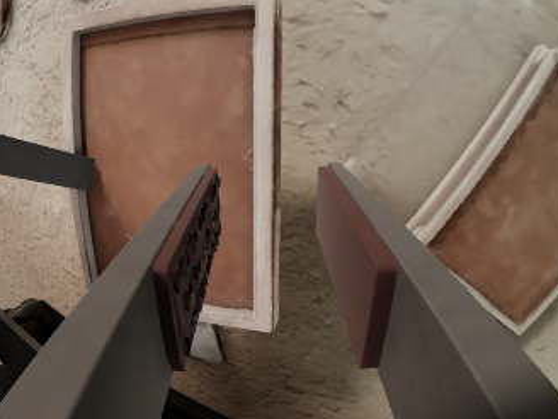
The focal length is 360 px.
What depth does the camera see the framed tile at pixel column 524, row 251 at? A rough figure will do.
9 inches
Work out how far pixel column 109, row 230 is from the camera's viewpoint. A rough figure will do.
8 inches
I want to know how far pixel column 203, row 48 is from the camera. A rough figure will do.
7 inches
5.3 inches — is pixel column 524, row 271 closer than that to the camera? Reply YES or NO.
NO
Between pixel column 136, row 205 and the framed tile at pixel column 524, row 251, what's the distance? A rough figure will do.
11 inches
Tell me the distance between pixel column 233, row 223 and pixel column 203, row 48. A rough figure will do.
4 inches
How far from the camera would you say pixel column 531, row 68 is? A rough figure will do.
8 inches
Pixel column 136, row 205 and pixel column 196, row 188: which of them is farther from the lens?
pixel column 136, row 205
